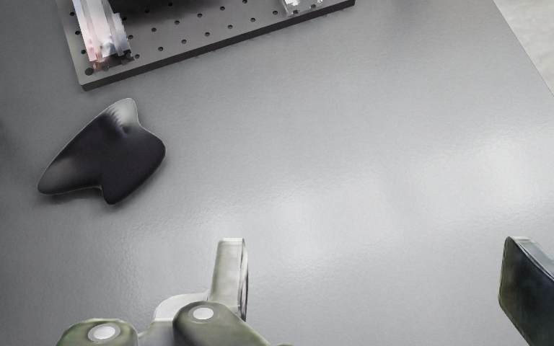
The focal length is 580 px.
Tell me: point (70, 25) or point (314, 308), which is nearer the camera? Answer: Point (314, 308)
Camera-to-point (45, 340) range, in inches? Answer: Approximately 20 inches
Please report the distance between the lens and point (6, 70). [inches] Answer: Approximately 24 inches
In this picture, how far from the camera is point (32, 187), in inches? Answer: Approximately 22 inches
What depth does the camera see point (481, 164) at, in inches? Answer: Approximately 22 inches
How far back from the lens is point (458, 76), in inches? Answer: Approximately 23 inches
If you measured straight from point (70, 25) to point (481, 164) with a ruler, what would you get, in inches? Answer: Approximately 17 inches
